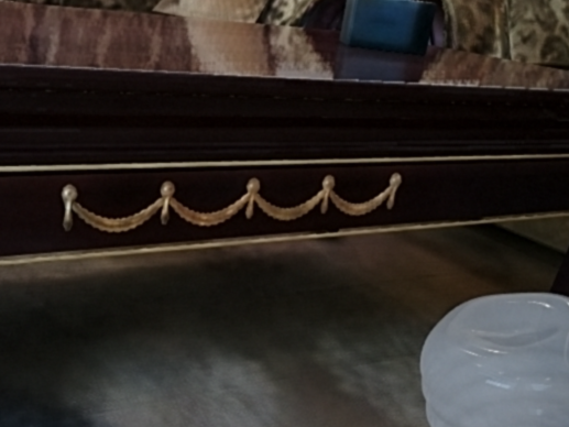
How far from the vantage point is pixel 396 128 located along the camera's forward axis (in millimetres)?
969

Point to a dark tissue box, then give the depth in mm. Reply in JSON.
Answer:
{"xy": [396, 33], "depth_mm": 1369}

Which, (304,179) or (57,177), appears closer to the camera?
(57,177)

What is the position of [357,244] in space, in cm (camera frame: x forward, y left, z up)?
(193.9, -18.6, -8.3)

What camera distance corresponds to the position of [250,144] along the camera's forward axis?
0.84m

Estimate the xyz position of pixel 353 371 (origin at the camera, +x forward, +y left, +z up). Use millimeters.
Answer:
(1273, -119, -273)

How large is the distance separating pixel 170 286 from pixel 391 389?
50.3 centimetres

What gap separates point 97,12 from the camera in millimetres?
1397

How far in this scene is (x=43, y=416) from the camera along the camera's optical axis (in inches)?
38.76

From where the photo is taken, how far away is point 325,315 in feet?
4.85

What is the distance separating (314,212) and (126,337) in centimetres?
49.9

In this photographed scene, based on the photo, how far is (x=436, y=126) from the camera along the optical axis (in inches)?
39.53

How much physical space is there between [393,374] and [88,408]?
53.9 cm

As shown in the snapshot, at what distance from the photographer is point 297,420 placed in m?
1.09

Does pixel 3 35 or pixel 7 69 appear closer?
pixel 7 69

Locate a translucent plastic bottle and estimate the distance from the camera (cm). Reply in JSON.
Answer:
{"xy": [502, 396], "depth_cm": 20.1}

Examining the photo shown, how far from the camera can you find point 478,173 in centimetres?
108.0

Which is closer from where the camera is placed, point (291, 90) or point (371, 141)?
point (291, 90)

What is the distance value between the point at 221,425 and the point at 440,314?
0.69 meters
